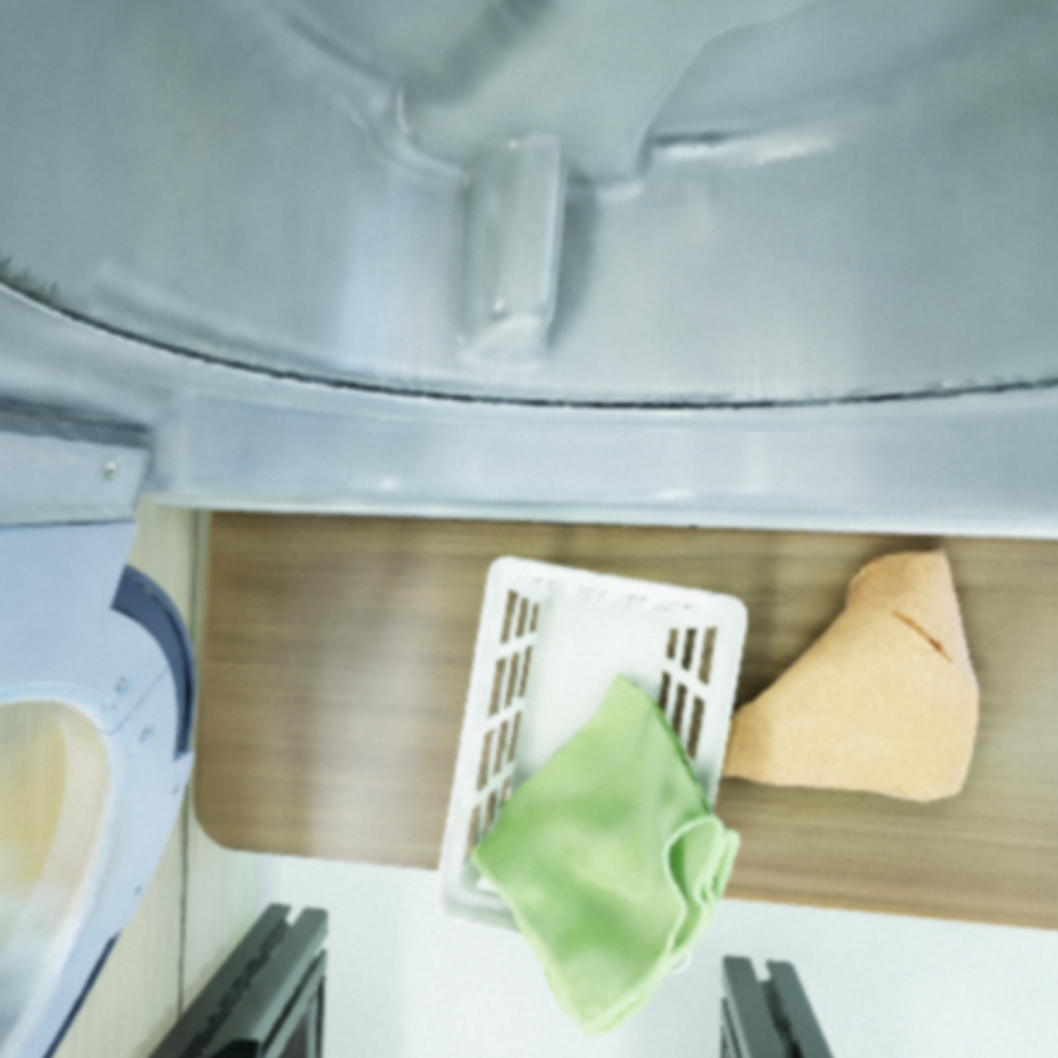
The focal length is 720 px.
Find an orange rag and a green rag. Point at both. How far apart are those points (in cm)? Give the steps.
Orange rag: at (842, 724), depth ≈ 29.7 cm
Green rag: at (615, 818), depth ≈ 29.5 cm
Difference in the image plane ≈ 10.1 cm
Depth difference = 29.7 − 29.5 = 0.2 cm
Straight-line distance = √(difference in the image plane² + depth difference²) = √(10.1² + 0.2²) = 10.1 cm
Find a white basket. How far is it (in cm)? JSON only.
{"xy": [598, 632], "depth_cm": 33.8}
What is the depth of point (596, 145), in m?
0.21
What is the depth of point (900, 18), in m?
0.17
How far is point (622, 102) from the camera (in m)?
0.19
